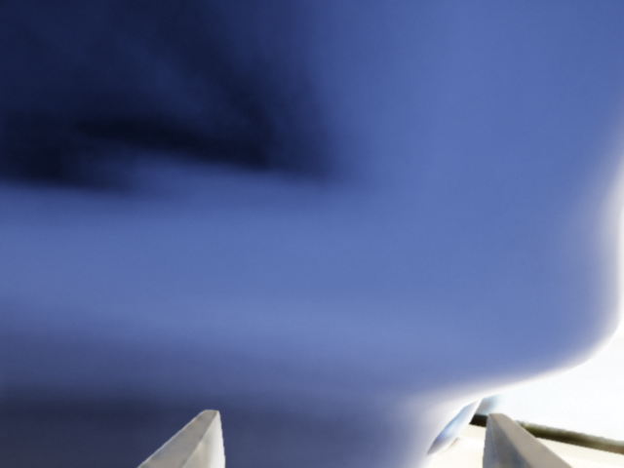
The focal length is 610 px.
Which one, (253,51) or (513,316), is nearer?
(253,51)

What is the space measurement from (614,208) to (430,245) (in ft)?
0.186

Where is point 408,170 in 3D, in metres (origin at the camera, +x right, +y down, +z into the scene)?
(0.025, -0.017, 0.159)

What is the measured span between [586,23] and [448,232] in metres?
0.064

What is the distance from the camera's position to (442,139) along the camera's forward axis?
153 millimetres

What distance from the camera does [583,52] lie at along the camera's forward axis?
0.138 m

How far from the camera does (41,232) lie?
0.172 m

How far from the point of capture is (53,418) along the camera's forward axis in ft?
0.804

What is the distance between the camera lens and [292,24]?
13.3 centimetres

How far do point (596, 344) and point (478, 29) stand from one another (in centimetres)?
13.5

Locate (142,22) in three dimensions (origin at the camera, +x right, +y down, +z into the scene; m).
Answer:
(-0.036, -0.045, 0.132)

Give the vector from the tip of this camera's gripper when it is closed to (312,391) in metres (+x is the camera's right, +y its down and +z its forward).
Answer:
(-0.007, 0.022, 0.120)

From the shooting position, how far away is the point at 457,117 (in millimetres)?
149

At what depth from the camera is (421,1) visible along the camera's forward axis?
0.426 ft

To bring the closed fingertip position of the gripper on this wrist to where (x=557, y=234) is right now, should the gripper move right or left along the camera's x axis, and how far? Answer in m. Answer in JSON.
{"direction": "right", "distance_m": 0.063}

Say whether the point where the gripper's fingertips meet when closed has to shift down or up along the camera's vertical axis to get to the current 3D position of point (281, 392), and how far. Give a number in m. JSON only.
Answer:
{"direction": "down", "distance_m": 0.023}

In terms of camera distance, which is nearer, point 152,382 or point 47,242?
point 47,242

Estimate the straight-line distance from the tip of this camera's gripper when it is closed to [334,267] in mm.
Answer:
76

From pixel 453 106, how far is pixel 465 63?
0.43 inches

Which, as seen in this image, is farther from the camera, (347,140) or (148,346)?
(148,346)

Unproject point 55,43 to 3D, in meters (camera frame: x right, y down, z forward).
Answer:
(-0.056, -0.042, 0.134)

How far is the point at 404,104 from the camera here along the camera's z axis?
146 mm

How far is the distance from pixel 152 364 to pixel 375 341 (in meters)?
0.080

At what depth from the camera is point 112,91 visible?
14.2cm

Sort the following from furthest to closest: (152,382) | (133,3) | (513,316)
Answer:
1. (152,382)
2. (513,316)
3. (133,3)

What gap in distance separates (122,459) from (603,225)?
0.716 ft

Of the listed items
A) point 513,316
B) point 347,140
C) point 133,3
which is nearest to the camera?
point 133,3
